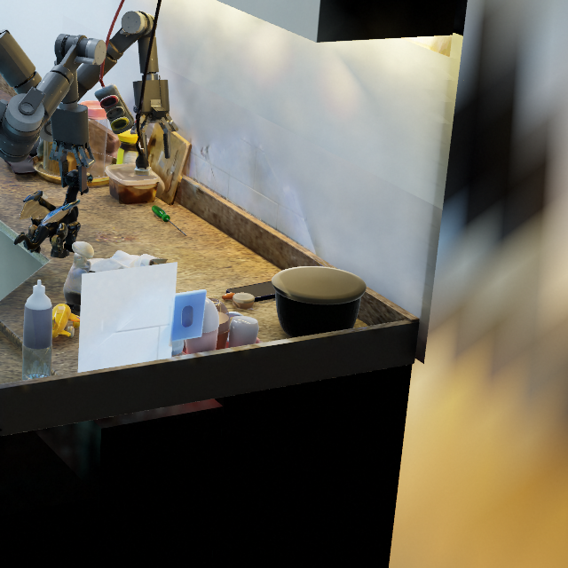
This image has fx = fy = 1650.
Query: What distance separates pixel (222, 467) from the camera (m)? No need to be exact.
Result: 3.4 meters.
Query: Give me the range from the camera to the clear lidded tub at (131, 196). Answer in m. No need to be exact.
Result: 4.3 meters.
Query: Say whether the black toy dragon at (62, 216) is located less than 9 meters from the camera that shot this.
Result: Yes.
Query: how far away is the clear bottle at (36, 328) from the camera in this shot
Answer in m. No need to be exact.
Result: 3.1 meters.
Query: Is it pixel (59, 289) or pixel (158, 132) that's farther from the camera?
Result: Pixel (158, 132).
